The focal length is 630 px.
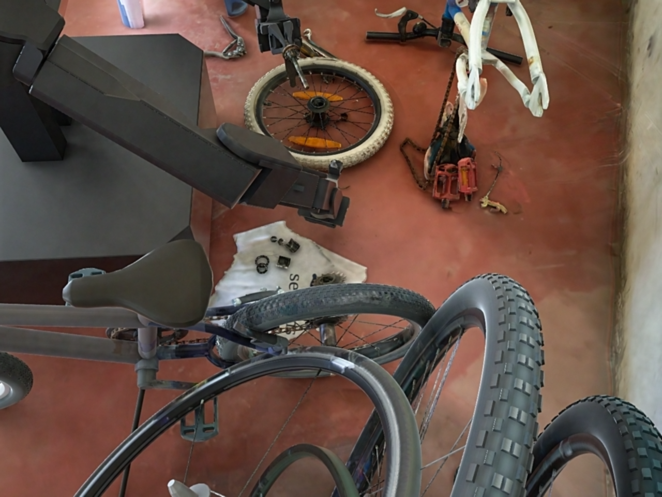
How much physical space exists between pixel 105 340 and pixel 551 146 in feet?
3.841

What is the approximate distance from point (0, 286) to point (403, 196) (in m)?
0.890

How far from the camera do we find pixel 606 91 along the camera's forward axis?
1.715 m

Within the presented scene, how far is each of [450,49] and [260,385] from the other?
1.108 m

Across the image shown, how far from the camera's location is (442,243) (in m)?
1.451

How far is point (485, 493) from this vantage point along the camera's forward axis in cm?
49.8

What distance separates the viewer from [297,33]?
1.480 meters

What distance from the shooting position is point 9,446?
120.1 cm

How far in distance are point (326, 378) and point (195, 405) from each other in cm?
31.0

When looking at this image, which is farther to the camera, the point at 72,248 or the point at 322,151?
the point at 322,151

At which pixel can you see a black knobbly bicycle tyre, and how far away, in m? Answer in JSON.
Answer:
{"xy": [514, 332], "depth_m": 0.617}

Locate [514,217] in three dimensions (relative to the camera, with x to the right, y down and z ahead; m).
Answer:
(0.435, -0.074, 1.492)

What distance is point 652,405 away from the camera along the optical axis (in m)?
1.088

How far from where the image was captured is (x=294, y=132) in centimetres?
162.8

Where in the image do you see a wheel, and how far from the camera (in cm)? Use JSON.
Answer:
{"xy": [396, 402], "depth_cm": 78.8}

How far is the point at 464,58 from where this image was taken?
1292mm

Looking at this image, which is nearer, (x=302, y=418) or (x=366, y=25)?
(x=302, y=418)

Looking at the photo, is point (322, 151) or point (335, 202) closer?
point (335, 202)

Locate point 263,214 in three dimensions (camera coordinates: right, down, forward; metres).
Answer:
(-0.160, -0.081, 1.491)
